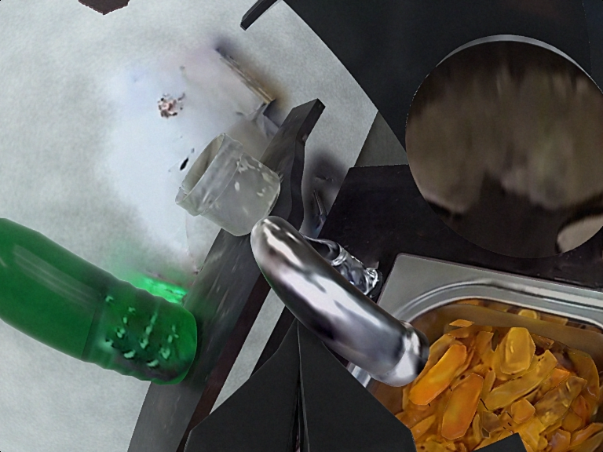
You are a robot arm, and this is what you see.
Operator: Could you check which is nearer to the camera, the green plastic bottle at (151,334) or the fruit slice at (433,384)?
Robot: green plastic bottle
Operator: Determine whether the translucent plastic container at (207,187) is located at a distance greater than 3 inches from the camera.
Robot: yes
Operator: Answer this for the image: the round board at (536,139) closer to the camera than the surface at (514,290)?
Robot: yes
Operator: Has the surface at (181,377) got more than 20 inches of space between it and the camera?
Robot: no
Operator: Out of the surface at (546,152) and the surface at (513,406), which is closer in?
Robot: surface at (546,152)
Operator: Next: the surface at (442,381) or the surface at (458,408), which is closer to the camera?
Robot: surface at (458,408)
